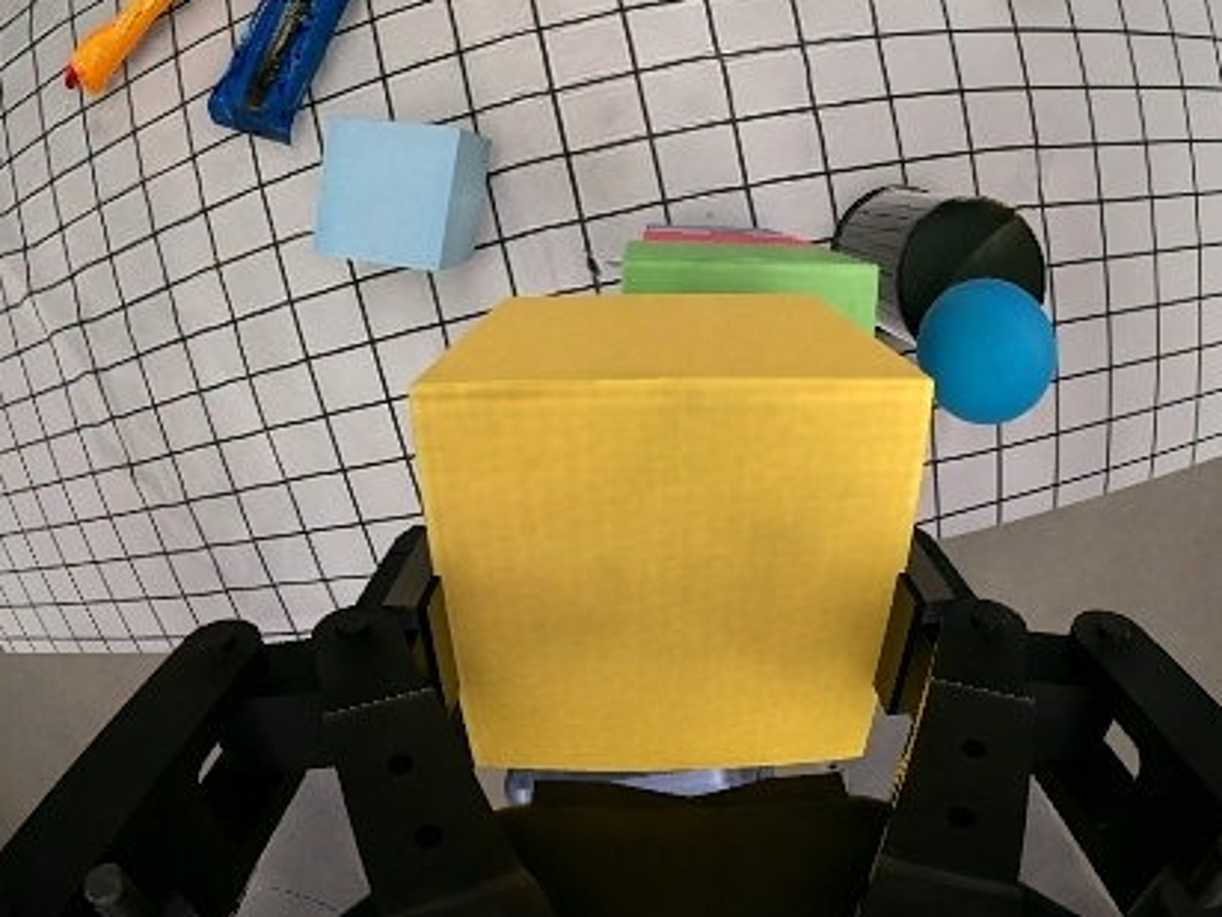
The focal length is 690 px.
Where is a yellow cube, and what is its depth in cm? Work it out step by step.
Pixel: (648, 520)
Opposite edges: (427, 532), (912, 532)
Span in pixels = 912 − 427 = 485 px
Physical span ≈ 7.0 cm
Depth = focal length × physical span / span in pixels = 690 × 7.0 / 485 = 10.0 cm
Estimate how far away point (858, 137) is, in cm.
35.9
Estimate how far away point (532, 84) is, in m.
0.35
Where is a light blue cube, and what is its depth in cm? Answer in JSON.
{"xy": [369, 209], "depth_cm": 30.7}
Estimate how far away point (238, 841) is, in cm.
6.4
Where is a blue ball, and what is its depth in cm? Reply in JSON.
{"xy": [995, 339], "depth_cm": 23.7}
